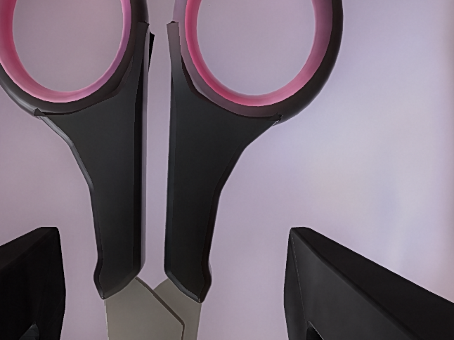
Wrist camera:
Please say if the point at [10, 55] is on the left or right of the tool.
left
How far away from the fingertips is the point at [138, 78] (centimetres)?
3.0 cm
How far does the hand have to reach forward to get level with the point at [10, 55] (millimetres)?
20 mm
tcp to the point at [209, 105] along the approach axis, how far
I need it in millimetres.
13 mm
